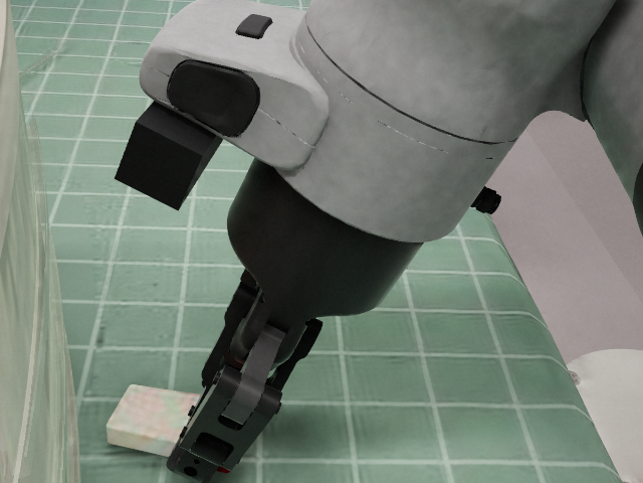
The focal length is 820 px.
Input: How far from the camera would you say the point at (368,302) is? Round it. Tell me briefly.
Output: The point at (368,302) sits about 0.32m away.
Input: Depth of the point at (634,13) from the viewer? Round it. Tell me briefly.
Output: I'd say 0.25m.
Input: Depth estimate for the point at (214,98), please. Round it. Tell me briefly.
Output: That's 0.28m.
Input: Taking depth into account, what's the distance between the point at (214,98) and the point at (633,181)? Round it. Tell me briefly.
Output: roughly 0.14m
